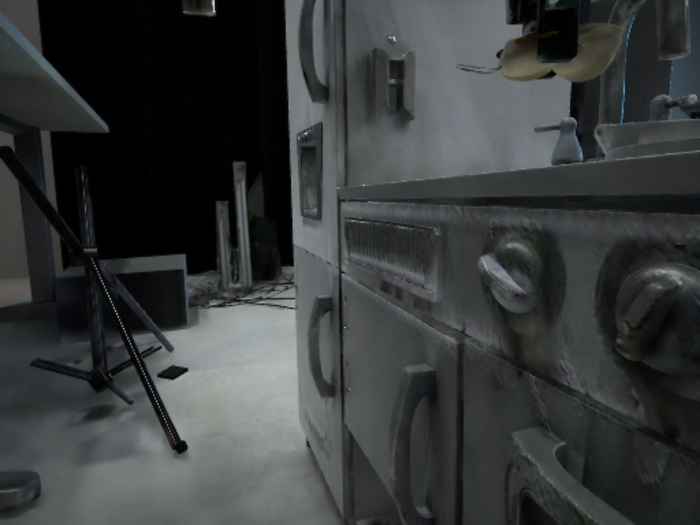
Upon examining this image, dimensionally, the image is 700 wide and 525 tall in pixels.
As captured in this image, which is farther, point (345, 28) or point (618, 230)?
point (345, 28)

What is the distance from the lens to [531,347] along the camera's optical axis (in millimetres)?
209

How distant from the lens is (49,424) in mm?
865

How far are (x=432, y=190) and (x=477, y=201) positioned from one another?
0.067m

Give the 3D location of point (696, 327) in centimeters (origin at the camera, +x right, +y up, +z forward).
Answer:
(10.0, -1.9, 13.1)

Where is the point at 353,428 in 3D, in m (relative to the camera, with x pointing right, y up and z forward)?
(0.004, -0.175, 0.476)

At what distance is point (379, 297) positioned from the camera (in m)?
0.383

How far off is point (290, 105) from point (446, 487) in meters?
0.568

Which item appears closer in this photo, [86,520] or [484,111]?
[484,111]

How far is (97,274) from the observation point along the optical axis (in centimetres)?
94.8

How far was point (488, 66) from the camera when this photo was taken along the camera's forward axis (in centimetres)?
51.3

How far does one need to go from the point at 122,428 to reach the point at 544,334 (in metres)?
0.868

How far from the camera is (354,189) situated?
1.382ft

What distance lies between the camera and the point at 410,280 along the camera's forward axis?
1.035 ft

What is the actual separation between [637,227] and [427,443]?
0.701 ft

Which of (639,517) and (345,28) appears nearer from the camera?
(639,517)

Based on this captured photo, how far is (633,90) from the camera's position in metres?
1.482
